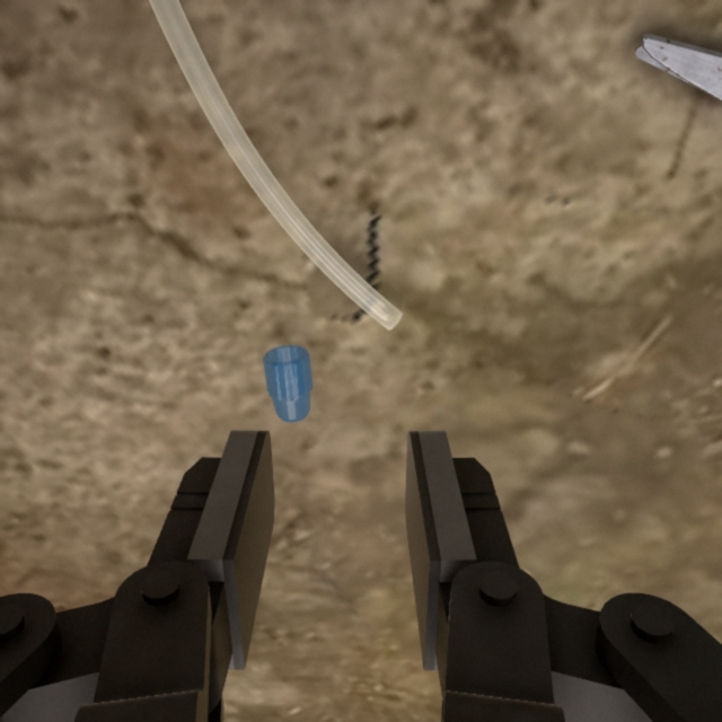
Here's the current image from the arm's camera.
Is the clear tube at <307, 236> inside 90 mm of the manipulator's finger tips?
Yep
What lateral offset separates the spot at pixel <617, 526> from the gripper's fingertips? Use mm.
Right by 78 mm
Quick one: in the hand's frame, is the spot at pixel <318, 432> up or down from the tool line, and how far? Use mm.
Down by 22 mm
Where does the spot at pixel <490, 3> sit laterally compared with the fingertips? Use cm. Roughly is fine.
Right by 3 cm
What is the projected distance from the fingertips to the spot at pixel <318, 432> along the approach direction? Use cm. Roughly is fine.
Roughly 5 cm
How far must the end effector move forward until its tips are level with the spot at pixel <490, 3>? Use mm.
Roughly 55 mm
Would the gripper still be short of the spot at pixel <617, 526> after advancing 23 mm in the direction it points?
Yep
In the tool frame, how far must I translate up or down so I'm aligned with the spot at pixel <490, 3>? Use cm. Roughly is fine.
Up by 8 cm
